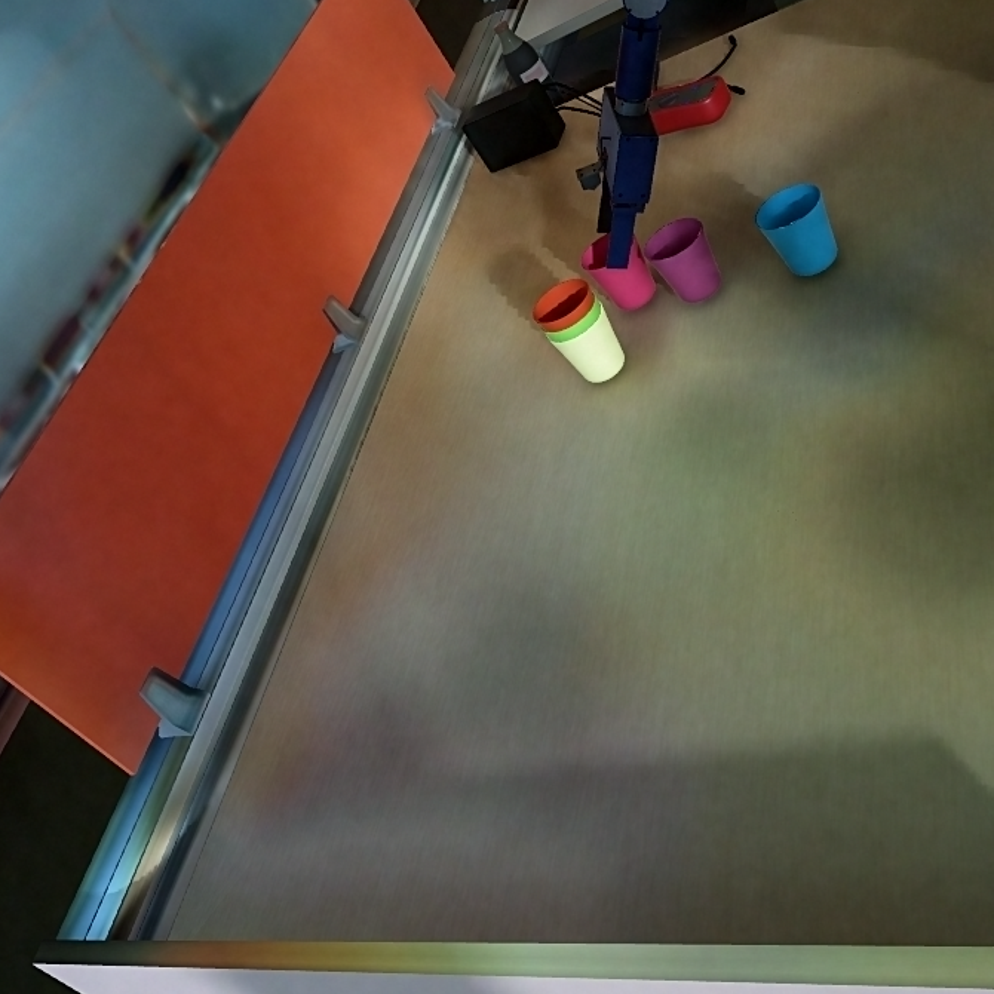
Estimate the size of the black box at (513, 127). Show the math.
Actual span ≈ 14.5 cm
Endpoints: (473, 145), (550, 111)
Span in the image = √((550 - 473)² + (145 - 111)²) = 84 px
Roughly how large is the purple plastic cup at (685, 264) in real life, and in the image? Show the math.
Actual span ≈ 10.4 cm
Endpoints: (666, 225), (703, 299)
Span in the image = √((703 - 666)² + (299 - 225)²) = 83 px
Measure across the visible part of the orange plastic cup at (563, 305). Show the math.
Actual span ≈ 7.8 cm
Endpoints: (535, 320), (591, 291)
Span in the image = √((591 - 535)² + (320 - 291)²) = 63 px
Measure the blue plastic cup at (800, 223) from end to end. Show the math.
Actual span ≈ 10.4 cm
Endpoints: (777, 192), (830, 264)
Span in the image = √((830 - 777)² + (264 - 192)²) = 89 px
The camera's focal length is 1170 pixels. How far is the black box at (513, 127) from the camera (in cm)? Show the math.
Distance = focal length × actual span / span in the image = 1170 × 14.5 / 84 = 202.0 cm
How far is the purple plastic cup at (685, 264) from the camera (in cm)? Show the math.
Distance = focal length × actual span / span in the image = 1170 × 10.4 / 83 = 146.6 cm
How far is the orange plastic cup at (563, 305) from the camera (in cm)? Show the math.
Distance = focal length × actual span / span in the image = 1170 × 7.8 / 63 = 144.9 cm
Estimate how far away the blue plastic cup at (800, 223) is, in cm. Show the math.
Distance = focal length × actual span / span in the image = 1170 × 10.4 / 89 = 136.7 cm
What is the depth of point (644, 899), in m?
0.940
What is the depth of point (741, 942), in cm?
87.1
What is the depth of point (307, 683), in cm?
138.0
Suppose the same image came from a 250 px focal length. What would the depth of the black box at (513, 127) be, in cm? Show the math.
Distance = focal length × actual span / span in the image = 250 × 14.5 / 84 = 43.2 cm
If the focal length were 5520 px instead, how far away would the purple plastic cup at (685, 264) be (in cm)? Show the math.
Distance = focal length × actual span / span in the image = 5520 × 10.4 / 83 = 691.7 cm
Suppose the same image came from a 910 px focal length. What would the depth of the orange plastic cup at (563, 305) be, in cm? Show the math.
Distance = focal length × actual span / span in the image = 910 × 7.8 / 63 = 112.7 cm
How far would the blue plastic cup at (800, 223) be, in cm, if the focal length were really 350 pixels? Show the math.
Distance = focal length × actual span / span in the image = 350 × 10.4 / 89 = 40.9 cm
